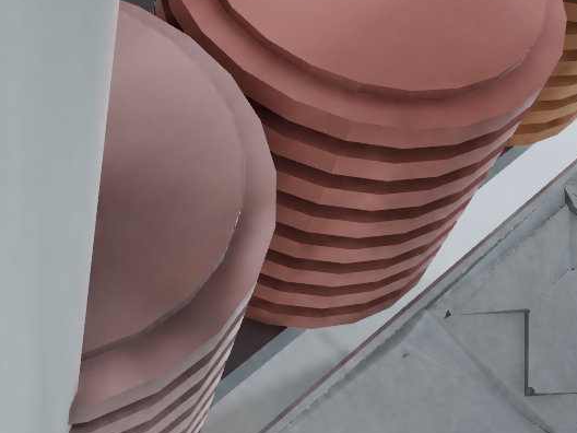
Which is closest to the camera between the point at (237, 218) and the point at (442, 49)?
Answer: The point at (237, 218)
Is the point at (157, 50) at a shallower depth than the point at (337, 272)?
Answer: Yes
How much distance separates the camera from the point at (282, 21)?
Answer: About 35.6 cm
Quick one: depth of the point at (260, 179)?
Answer: About 32.1 cm
